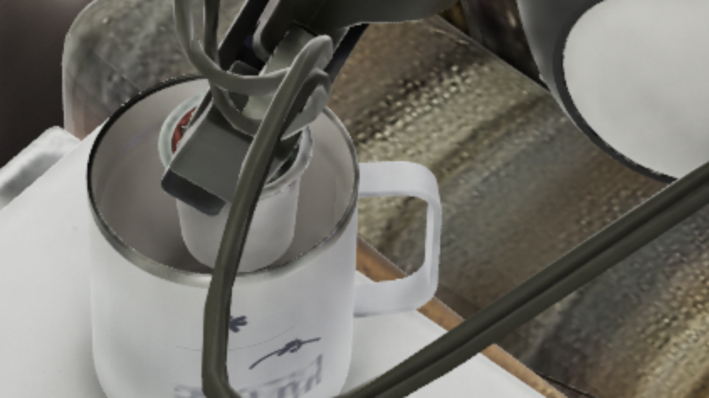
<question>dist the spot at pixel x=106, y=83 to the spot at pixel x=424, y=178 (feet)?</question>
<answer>0.8</answer>
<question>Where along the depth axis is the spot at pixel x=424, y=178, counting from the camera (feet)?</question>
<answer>4.2</answer>
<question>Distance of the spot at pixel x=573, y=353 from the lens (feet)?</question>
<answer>4.6</answer>
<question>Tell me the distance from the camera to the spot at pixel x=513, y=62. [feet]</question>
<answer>5.0</answer>
